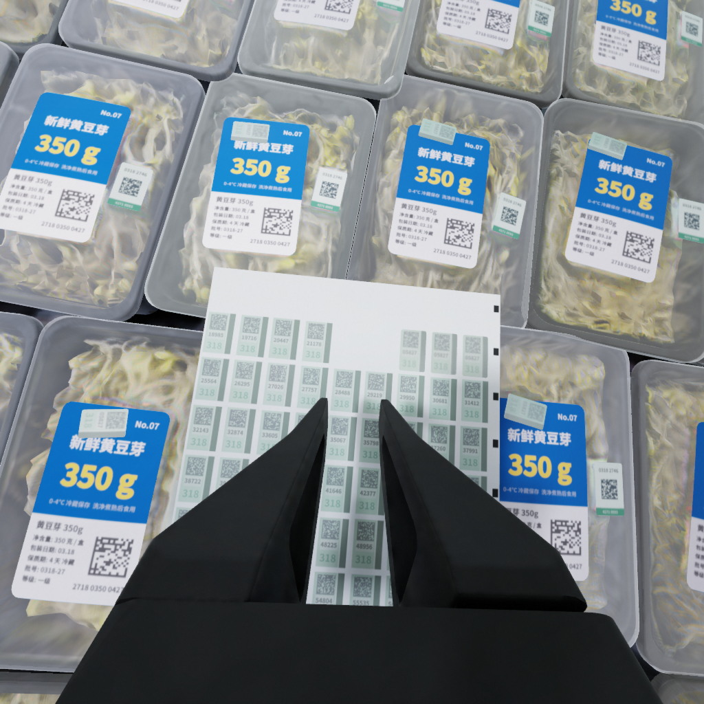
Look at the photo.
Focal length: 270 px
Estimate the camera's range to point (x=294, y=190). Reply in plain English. Roughly 18.5 centimetres.
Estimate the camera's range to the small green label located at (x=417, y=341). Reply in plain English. Roughly 16.6 centimetres.
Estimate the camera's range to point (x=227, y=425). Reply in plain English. Roughly 15.5 centimetres.
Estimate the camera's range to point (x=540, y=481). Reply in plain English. Roughly 16.2 centimetres.
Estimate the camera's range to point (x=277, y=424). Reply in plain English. Roughly 15.6 centimetres.
